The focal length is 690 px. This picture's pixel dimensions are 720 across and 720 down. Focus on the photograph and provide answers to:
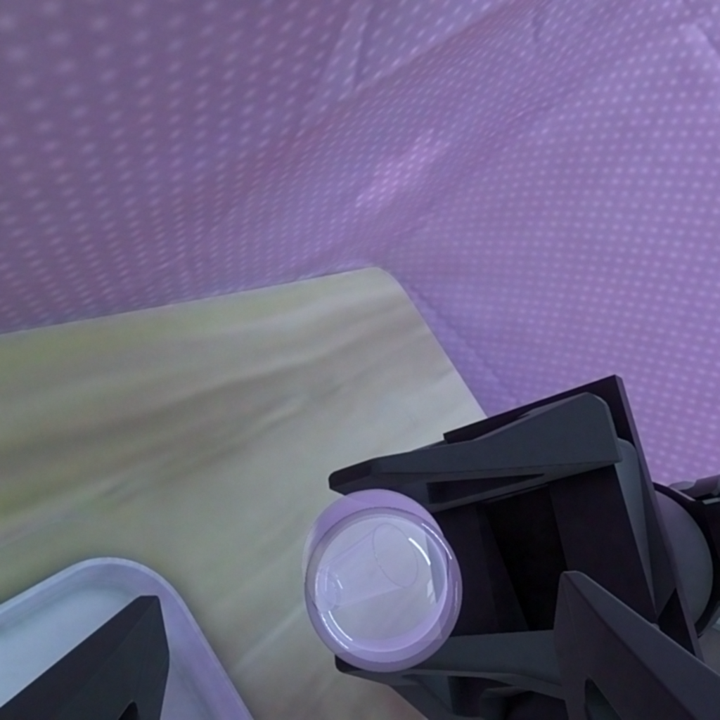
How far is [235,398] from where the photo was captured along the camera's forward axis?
1.326 ft

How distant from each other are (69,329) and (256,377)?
0.12m

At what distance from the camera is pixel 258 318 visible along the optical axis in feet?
1.52

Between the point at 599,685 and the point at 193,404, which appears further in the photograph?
the point at 193,404

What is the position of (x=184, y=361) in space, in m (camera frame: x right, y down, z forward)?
(-0.098, 0.001, 0.389)

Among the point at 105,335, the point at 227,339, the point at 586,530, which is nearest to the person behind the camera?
the point at 586,530

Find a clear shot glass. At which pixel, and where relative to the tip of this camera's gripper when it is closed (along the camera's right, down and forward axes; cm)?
(361, 551), offset (0.0, -1.0, -0.1)

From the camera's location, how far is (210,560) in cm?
33.0

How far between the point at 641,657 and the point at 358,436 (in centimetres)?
40.2

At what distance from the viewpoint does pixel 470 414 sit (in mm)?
625

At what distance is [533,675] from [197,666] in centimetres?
18.3

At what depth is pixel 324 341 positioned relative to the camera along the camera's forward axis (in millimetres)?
509

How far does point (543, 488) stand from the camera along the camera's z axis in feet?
0.73

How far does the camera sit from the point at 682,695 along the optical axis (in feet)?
0.22

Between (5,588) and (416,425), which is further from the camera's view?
(416,425)

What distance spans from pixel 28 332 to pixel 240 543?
0.469 ft

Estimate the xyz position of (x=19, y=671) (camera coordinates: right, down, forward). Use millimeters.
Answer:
(-119, 108, 241)

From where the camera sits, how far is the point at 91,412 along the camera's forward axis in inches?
12.78
